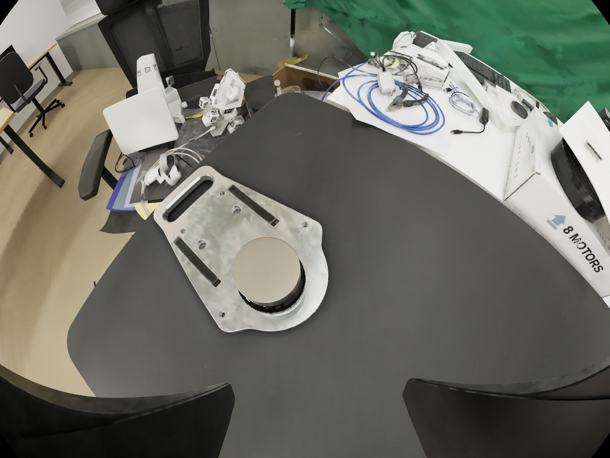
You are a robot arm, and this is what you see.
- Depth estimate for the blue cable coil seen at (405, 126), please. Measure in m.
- 0.471 m
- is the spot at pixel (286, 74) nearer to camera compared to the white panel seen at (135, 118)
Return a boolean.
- False
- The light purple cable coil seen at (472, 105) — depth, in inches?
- 21.5 in
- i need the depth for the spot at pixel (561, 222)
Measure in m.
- 0.328 m
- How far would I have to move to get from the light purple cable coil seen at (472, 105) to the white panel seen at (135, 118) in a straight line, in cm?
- 97.9 cm
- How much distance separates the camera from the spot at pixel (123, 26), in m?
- 0.553 m
